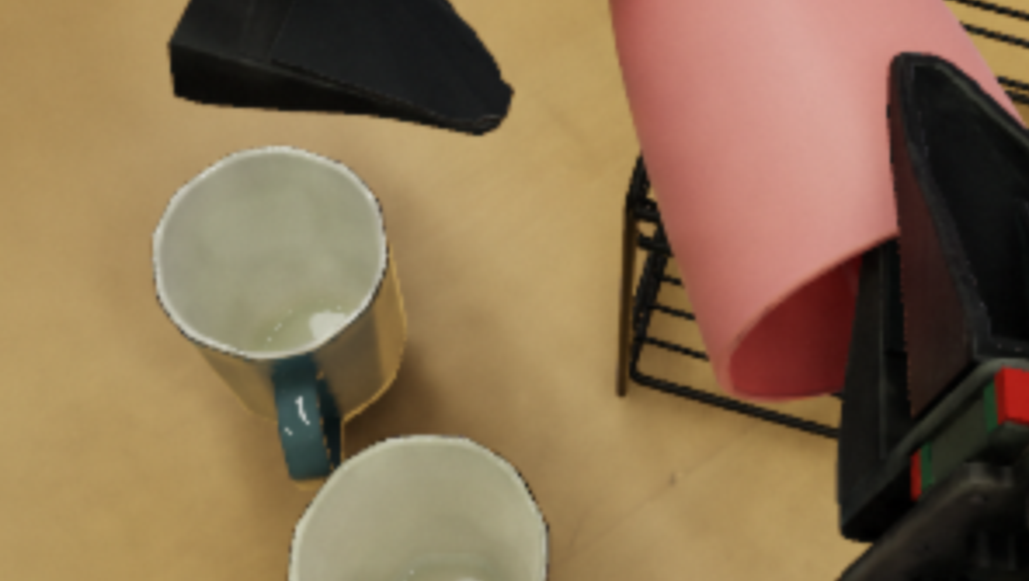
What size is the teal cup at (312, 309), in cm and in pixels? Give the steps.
True size ≈ 11.0 cm
Edge pixels: (205, 168), (378, 396)
Apparent size = √((378 - 205)² + (396 - 168)²) = 286 px
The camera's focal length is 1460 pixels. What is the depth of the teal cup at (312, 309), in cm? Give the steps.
Distance = focal length · true size / apparent size = 1460 · 11.0 / 286 = 56.2 cm
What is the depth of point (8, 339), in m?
0.618
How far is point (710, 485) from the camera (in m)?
0.614
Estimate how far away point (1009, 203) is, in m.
0.258
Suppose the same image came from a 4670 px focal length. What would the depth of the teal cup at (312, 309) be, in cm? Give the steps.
Distance = focal length · true size / apparent size = 4670 · 11.0 / 286 = 179.6 cm
